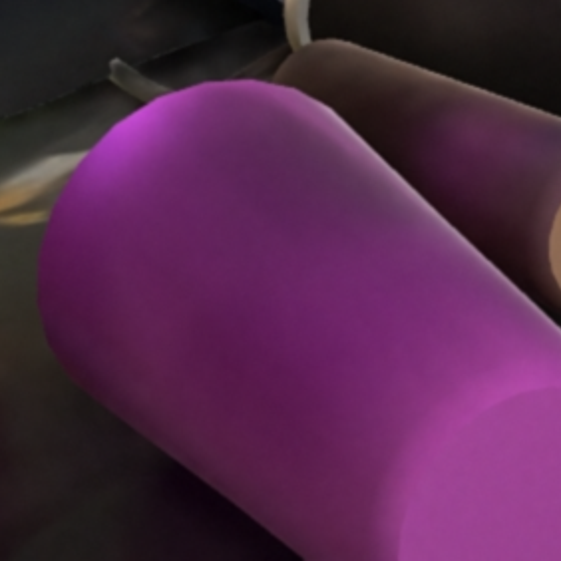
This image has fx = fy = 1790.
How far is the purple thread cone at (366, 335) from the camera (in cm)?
23.3
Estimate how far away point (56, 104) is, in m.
0.47
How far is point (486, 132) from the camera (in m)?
0.31
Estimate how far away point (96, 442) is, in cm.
28.4
